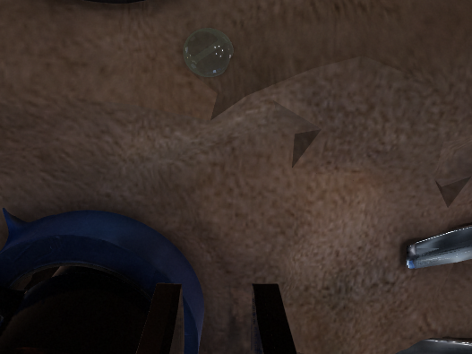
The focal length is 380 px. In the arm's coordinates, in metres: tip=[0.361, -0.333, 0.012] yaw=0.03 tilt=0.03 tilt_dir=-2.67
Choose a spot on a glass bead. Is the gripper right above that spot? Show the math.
Glass bead: at (205, 49)
Where the gripper would land: (225, 198)
Offset right in the image ≈ -0.008 m
Offset up in the image ≈ 0.067 m
Image right, in the arm's axes = (cos(yaw), sin(yaw)) = (cos(0.03), sin(0.03)) = (1.000, 0.030)
Image up, in the arm's axes = (-sin(yaw), cos(yaw)) = (-0.030, 1.000)
Move = offset right * image right + offset up * image up = -0.008 * (1.000, 0.030) + 0.067 * (-0.030, 1.000) = (-0.010, 0.067) m
New position = tip + move = (0.361, -0.333) + (-0.010, 0.067) = (0.351, -0.266) m
Distance to move = sqrt((-0.010)^2 + 0.067^2) = 0.068 m
Lined up (within 0.02 m)? 0.068 >= 0.02, so no
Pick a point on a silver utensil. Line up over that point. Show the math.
Silver utensil: at (458, 251)
Where the gripper would land: (225, 198)
Offset right in the image ≈ 0.110 m
Offset up in the image ≈ -0.023 m
Image right, in the arm's axes = (cos(yaw), sin(yaw)) = (cos(0.03), sin(0.03)) = (1.000, 0.030)
Image up, in the arm's axes = (-sin(yaw), cos(yaw)) = (-0.030, 1.000)
Move = offset right * image right + offset up * image up = 0.110 * (1.000, 0.030) + (-0.023) * (-0.030, 1.000) = (0.111, -0.020) m
New position = tip + move = (0.361, -0.333) + (0.111, -0.020) = (0.472, -0.353) m
Distance to move = sqrt(0.111^2 + (-0.020)^2) = 0.113 m
Lined up to begin with (within 0.02 m)? 0.113 >= 0.02, so no
